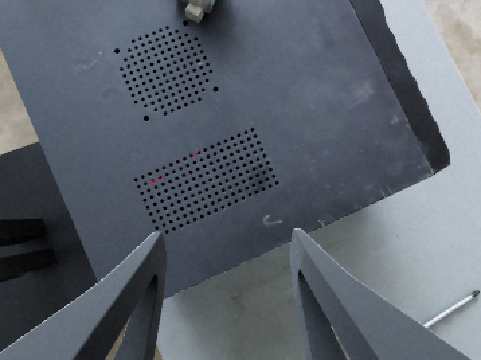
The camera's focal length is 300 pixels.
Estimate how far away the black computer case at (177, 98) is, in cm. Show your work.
Physical size ≈ 35.7 cm
Edges: (44, 154), (384, 12)
Size in the image = √((384 − 44)² + (154 − 12)²) = 368 px
Distance from the camera = focal length × physical size / size in the image = 300 × 35.7 / 368 = 29.1 cm
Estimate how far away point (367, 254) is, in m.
0.45
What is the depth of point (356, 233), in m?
0.45
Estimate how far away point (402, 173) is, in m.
0.29
